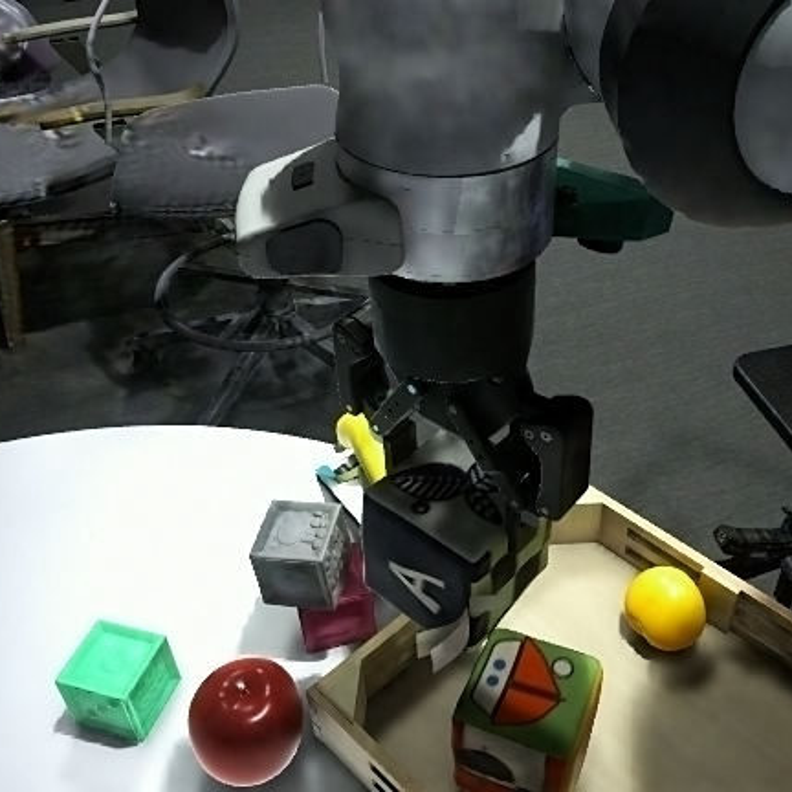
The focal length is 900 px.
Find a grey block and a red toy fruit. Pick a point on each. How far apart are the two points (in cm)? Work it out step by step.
Grey block: at (288, 560), depth ≈ 61.2 cm
Red toy fruit: at (266, 699), depth ≈ 57.1 cm
Difference in the image plane ≈ 8.1 cm
Depth difference = 61.2 - 57.1 = 4.1 cm
Distance = √(difference in the image plane² + depth difference²) = √(8.1² + 4.1²) = 9.1 cm
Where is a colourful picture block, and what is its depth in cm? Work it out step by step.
Location: (536, 706)
Opposite edges: (456, 702), (589, 736)
Span in the image = √((589 - 456)² + (736 - 702)²) = 137 px
True span ≈ 8.4 cm
Distance = focal length × true span / span in the image = 900 × 8.4 / 137 = 55.2 cm
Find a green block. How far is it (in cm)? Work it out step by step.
Location: (112, 690)
Opposite edges: (89, 727), (147, 630)
Span in the image = √((147 - 89)² + (727 - 630)²) = 113 px
True span ≈ 7.9 cm
Distance = focal length × true span / span in the image = 900 × 7.9 / 113 = 62.9 cm
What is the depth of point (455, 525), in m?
0.458
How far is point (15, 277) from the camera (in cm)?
214.0
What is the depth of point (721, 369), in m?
2.141
